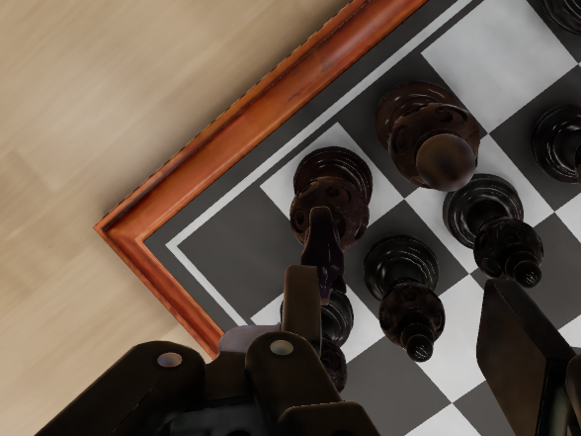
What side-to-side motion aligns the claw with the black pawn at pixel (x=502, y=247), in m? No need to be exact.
Right by 0.04 m.
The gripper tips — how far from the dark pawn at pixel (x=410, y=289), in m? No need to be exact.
Approx. 0.07 m.
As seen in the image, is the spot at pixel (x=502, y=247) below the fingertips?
No.
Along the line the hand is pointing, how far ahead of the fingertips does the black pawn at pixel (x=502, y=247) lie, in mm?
Approx. 52 mm.
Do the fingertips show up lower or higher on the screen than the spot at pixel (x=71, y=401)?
Higher.
